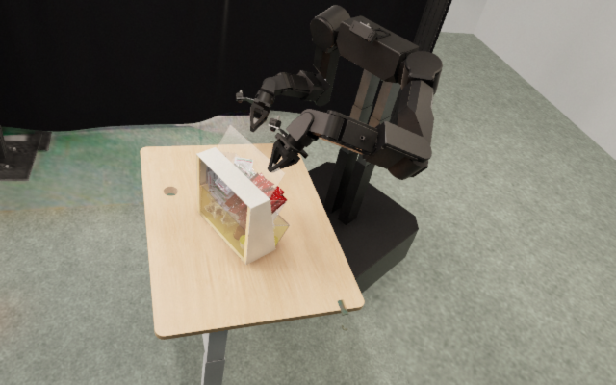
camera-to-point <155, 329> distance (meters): 1.29
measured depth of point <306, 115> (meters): 1.31
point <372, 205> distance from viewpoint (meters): 2.43
